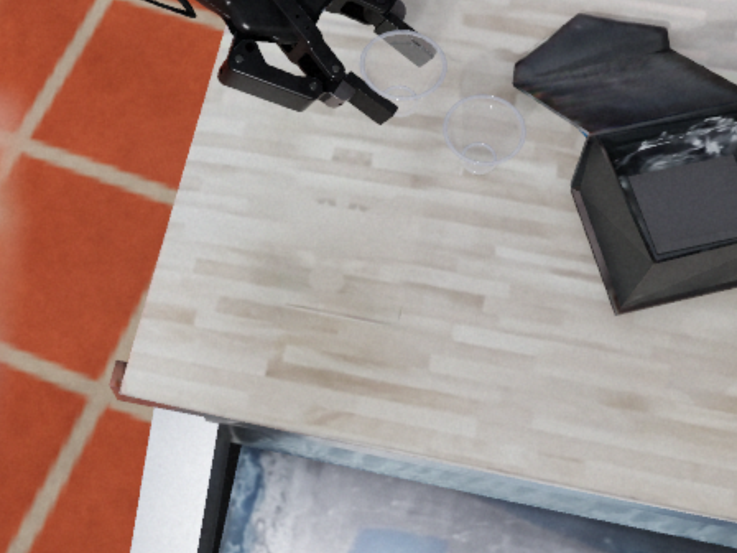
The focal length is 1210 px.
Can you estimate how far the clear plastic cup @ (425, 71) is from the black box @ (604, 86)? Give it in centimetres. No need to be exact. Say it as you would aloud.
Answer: thirteen centimetres
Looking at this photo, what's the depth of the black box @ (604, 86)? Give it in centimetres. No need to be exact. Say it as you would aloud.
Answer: eighty-one centimetres
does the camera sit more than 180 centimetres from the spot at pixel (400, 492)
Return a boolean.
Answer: false
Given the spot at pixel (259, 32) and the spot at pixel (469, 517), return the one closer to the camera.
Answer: the spot at pixel (259, 32)
